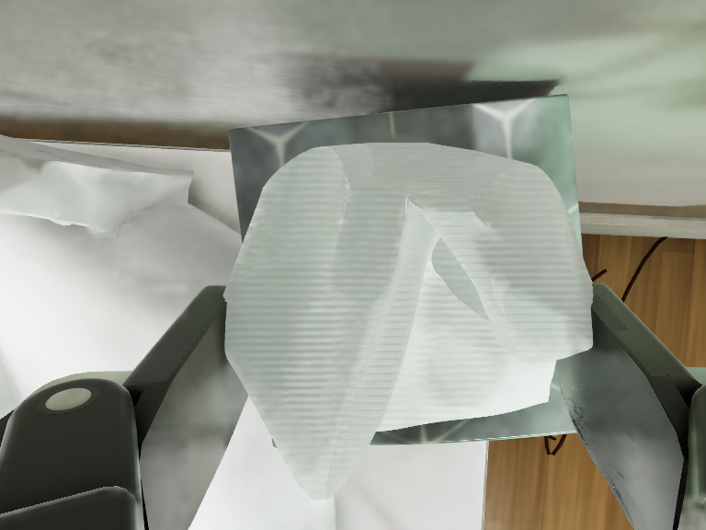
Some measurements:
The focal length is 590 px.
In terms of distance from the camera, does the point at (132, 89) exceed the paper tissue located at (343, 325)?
yes

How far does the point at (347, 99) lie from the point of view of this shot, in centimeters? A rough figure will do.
23

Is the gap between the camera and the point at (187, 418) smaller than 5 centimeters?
no

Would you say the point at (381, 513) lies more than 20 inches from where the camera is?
no

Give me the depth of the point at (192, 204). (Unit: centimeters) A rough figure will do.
32

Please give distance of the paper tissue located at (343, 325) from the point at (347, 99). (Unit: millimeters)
176

